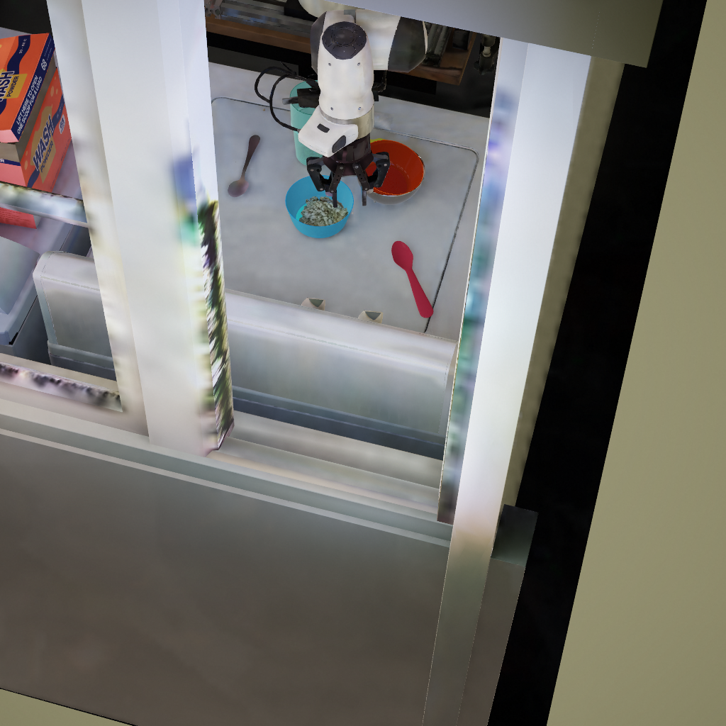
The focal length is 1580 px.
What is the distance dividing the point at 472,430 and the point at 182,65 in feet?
2.059

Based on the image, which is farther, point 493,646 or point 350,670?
point 350,670

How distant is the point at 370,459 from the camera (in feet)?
7.537

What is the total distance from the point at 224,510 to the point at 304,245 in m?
0.571

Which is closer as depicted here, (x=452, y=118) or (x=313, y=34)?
(x=313, y=34)

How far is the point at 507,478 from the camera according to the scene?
216.8 cm

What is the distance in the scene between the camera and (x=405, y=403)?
8.149 feet

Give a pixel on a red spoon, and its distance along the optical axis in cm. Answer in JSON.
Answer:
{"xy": [400, 254], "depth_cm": 272.5}

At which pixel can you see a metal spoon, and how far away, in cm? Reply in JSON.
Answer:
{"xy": [243, 184], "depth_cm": 280.3}

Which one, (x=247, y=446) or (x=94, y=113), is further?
(x=247, y=446)

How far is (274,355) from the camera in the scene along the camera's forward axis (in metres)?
2.472

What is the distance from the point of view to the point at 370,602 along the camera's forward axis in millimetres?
2480

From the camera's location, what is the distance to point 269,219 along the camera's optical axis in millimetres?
2762

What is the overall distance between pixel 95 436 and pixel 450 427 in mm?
572

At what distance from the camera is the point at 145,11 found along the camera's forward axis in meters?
1.598

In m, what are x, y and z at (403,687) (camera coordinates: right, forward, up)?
(0.069, 2.702, -0.556)

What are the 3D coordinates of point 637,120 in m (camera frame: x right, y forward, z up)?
(0.725, 4.177, 0.643)

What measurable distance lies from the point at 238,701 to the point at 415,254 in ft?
2.982

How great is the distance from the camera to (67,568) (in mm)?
2681
